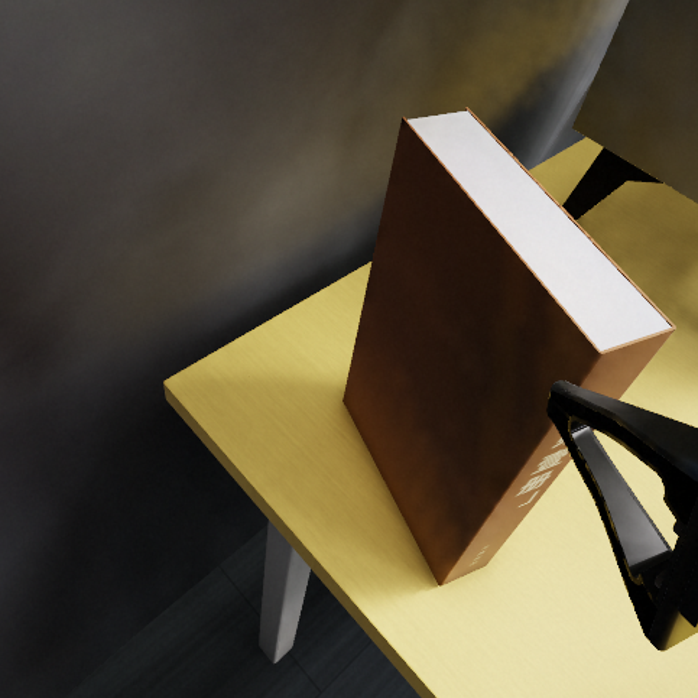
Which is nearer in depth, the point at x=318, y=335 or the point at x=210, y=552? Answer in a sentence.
The point at x=318, y=335 is closer.
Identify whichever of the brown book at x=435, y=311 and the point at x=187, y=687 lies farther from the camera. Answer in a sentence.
The point at x=187, y=687 is further away.
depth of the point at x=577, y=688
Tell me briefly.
Somewhere near 426 millimetres.
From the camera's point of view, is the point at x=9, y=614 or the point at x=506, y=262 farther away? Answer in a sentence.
The point at x=9, y=614 is the more distant one.
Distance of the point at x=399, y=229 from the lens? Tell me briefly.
370 millimetres or so.
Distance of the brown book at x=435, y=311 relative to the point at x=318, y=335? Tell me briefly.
About 239 millimetres.
